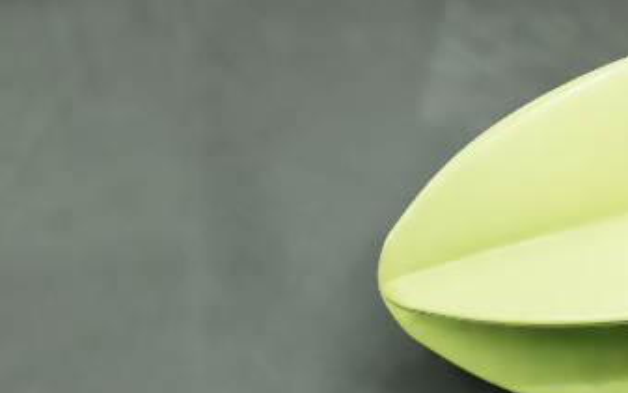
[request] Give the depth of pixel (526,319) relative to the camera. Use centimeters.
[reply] 47.0 centimetres
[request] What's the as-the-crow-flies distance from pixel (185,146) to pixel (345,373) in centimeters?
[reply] 5.1 centimetres
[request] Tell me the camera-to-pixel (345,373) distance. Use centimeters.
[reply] 50.1 centimetres
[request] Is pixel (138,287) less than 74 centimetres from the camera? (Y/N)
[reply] Y
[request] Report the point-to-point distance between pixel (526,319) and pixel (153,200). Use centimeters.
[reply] 7.6 centimetres
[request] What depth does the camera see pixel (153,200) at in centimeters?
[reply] 52.8 centimetres
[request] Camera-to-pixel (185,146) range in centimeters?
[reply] 53.6 centimetres
